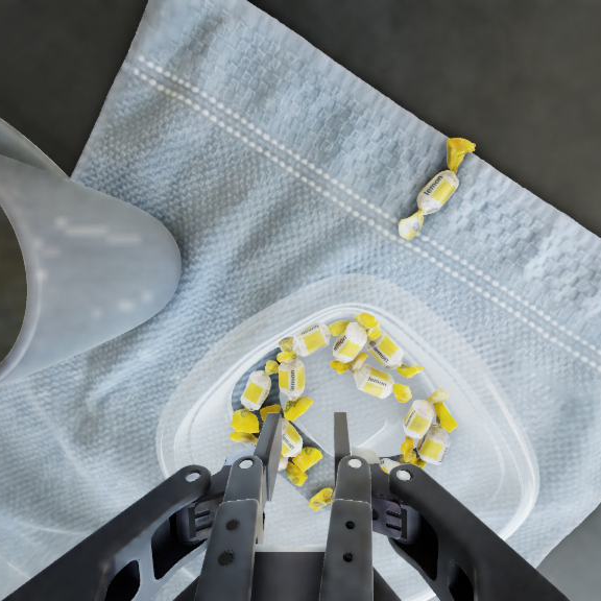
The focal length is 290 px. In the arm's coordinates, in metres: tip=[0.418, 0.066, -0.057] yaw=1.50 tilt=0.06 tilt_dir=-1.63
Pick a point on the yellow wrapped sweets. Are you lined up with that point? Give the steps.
Yellow wrapped sweets: at (309, 341)
Going straight down, the gripper lands at: (315, 393)
Gap right in the picture ≈ -0.002 m
Gap up in the picture ≈ 0.041 m
Picture right, in the arm's axes = (cos(yaw), sin(yaw)) = (cos(1.50), sin(1.50)) = (0.071, 0.997)
Picture up, in the arm's axes = (-sin(yaw), cos(yaw)) = (-0.997, 0.071)
Move = gap right * picture right + gap up * picture up = -0.002 * (0.071, 0.997) + 0.041 * (-0.997, 0.071) = (-0.041, 0.001) m
Target = tip + move = (0.418, 0.066) + (-0.041, 0.001) = (0.377, 0.067) m
Distance to move = sqrt((-0.041)^2 + 0.001^2) = 0.041 m
Lined up (within 0.02 m)? 0.041 >= 0.02, so no
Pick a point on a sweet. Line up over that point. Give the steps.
Sweet: at (292, 388)
Going straight down, the gripper lands at: (315, 393)
Gap right in the picture ≈ -0.014 m
Gap up in the picture ≈ 0.008 m
Picture right, in the arm's axes = (cos(yaw), sin(yaw)) = (cos(1.50), sin(1.50)) = (0.071, 0.997)
Picture up, in the arm's axes = (-sin(yaw), cos(yaw)) = (-0.997, 0.071)
Move = gap right * picture right + gap up * picture up = -0.014 * (0.071, 0.997) + 0.008 * (-0.997, 0.071) = (-0.009, -0.013) m
Target = tip + move = (0.418, 0.066) + (-0.009, -0.013) = (0.409, 0.053) m
Distance to move = sqrt((-0.009)^2 + (-0.013)^2) = 0.016 m
Lined up before moving (within 0.02 m)? 0.016 < 0.02, so yes
